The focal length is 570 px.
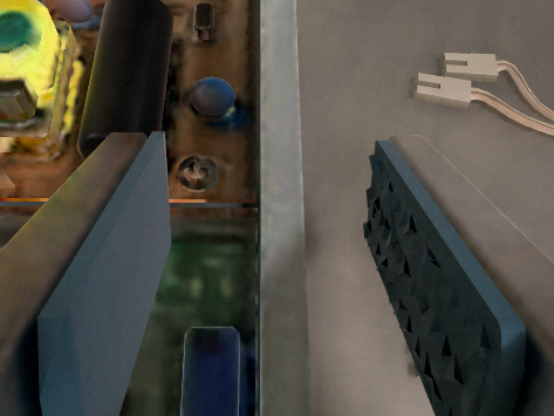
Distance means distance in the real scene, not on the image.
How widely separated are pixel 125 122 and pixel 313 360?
59 millimetres

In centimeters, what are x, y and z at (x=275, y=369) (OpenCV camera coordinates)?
(0.0, 2.2, 7.7)

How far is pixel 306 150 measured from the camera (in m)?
0.14

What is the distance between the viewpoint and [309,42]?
0.487 ft

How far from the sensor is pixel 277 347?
0.08 m

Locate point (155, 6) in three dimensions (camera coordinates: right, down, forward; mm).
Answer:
(-26, -43, 122)

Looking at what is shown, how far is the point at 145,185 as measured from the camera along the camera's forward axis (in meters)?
0.08

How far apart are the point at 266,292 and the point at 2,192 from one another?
66 mm

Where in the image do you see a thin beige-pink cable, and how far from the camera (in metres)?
(476, 93), 0.140 metres

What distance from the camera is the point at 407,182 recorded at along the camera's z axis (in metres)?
0.07

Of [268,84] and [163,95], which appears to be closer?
[268,84]

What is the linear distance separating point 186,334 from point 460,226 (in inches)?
2.17

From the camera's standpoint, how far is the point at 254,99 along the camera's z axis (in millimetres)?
129

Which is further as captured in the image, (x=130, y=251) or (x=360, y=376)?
(x=360, y=376)

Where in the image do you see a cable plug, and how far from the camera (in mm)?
(451, 87), 140 mm

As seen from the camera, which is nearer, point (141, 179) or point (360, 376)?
point (141, 179)

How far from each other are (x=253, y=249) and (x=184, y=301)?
17 millimetres

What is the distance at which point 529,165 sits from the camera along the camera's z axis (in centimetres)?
13.6

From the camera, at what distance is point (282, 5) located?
10.6 centimetres
